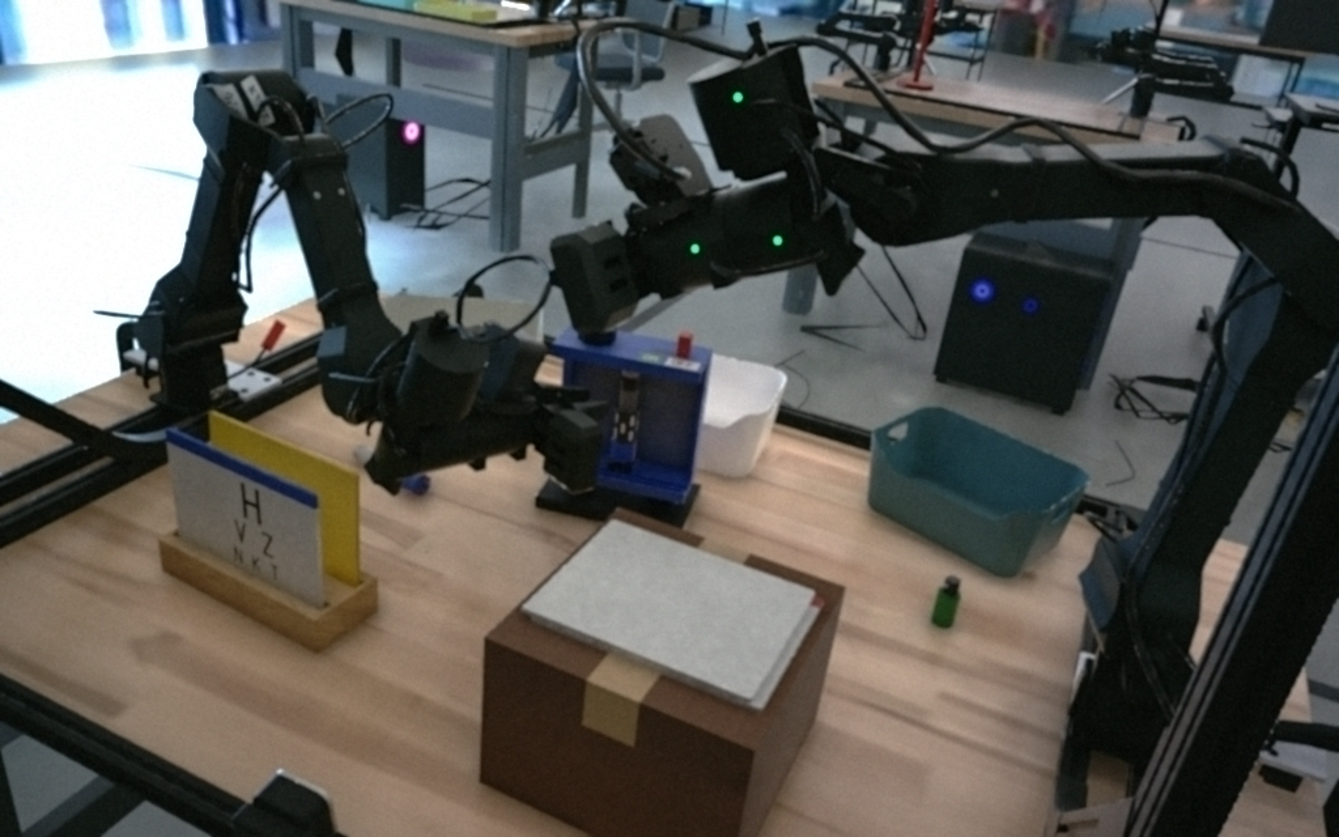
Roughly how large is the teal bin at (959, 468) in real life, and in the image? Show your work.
Real size ≈ 20.7 cm
Edge pixels: (872, 438), (1063, 534)
Size in pixels = √((1063 − 872)² + (534 − 438)²) = 214 px
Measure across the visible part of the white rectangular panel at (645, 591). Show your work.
Real size ≈ 16.0 cm
Edge pixels: (569, 561), (784, 648)
Size in pixels = √((784 − 569)² + (648 − 561)²) = 232 px
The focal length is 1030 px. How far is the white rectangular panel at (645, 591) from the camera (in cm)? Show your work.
Distance from the camera = focal length × real size / size in pixels = 1030 × 16.0 / 232 = 71.0 cm
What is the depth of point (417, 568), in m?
0.911
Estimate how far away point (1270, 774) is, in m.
0.783
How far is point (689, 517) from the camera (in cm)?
102.1
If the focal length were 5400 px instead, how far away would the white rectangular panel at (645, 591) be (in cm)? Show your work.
Distance from the camera = focal length × real size / size in pixels = 5400 × 16.0 / 232 = 372.4 cm
